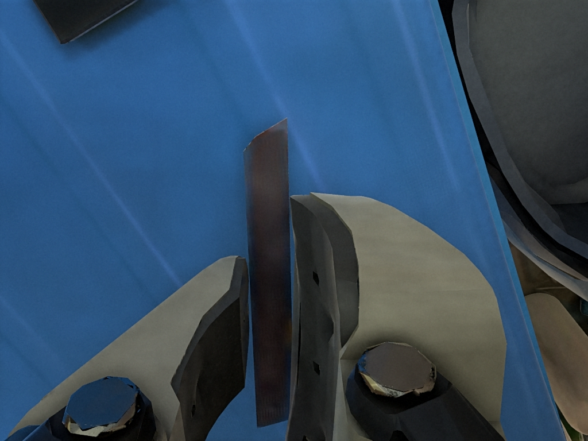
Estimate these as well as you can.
| the surface at (193, 382) z distance from camera | 3 inches |
| the loose blade seen at (265, 297) z distance from camera | 4 inches |
| the surface at (274, 184) z distance from camera | 4 inches |
